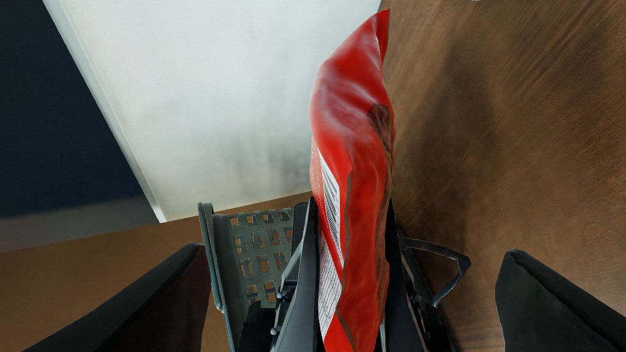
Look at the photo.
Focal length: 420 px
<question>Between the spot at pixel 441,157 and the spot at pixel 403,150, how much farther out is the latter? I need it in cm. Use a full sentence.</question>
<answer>Subtracting the depth of the spot at pixel 441,157 from that of the spot at pixel 403,150 gives 8.7 centimeters.</answer>
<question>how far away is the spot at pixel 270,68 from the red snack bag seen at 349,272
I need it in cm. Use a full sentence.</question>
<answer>The real-world distance between the red snack bag seen at 349,272 and the spot at pixel 270,68 is approximately 53.3 centimeters.</answer>
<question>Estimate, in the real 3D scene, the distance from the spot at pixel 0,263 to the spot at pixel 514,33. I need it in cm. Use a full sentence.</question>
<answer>distance from the spot at pixel 0,263 to the spot at pixel 514,33 is roughly 97.7 centimeters</answer>
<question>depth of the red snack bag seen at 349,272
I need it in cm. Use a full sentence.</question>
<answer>The range from the camera to the red snack bag seen at 349,272 is 9.7 centimeters.</answer>
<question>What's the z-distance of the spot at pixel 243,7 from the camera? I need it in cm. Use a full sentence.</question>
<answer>The distance between the lens and the spot at pixel 243,7 is 48.9 centimeters.</answer>
